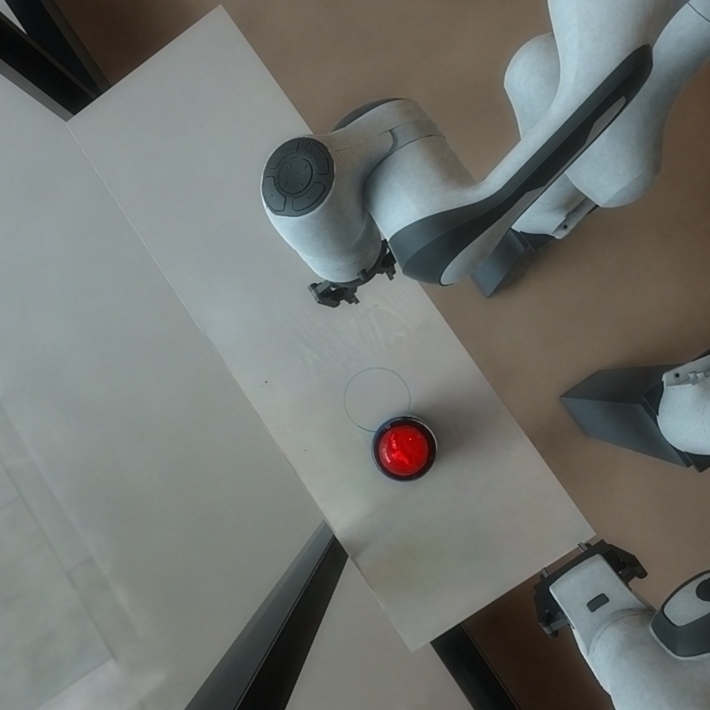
From the camera, how far is the button at (405,435)? Reply in plain English.
Answer:
I'd estimate 37.2 in.
From the camera, how far is pixel (593,277)? Reply in plain English.
Answer:
I'd estimate 69.2 in.
From the camera, how far is pixel (184,262)? Reply in plain English.
Answer:
I'd estimate 44.3 in.
From the camera, how far is pixel (328,363)? Reply in plain English.
Answer:
I'd estimate 42.7 in.
